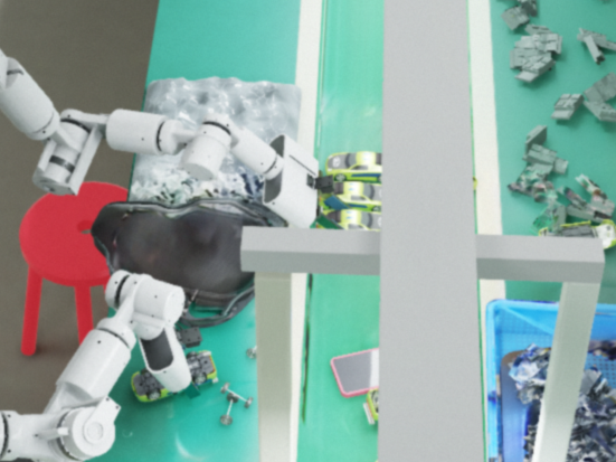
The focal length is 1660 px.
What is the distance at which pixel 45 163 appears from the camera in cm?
284.3

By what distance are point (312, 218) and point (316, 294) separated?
0.14 meters

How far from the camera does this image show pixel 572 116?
3221mm

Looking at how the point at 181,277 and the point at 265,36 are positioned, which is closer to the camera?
the point at 181,277

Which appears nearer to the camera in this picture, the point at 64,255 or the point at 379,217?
the point at 379,217

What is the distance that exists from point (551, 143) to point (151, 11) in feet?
5.72

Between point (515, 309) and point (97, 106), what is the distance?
182.7cm

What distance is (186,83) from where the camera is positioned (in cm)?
321.0

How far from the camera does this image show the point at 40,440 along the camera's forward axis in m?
2.24

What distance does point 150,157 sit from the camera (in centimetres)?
308.9

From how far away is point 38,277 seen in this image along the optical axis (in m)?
3.57

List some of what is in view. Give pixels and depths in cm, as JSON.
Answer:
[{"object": "grey post", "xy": [281, 451], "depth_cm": 203.5}]

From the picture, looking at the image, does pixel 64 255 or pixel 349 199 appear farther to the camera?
pixel 64 255

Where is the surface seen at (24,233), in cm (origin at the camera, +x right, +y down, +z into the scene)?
(-59.0, 0.5, 345.3)

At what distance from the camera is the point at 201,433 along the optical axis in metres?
2.71

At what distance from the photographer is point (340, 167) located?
122.02 inches

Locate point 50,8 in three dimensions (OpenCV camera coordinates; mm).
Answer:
(-715, -618, 4604)

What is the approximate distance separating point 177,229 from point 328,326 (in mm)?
318
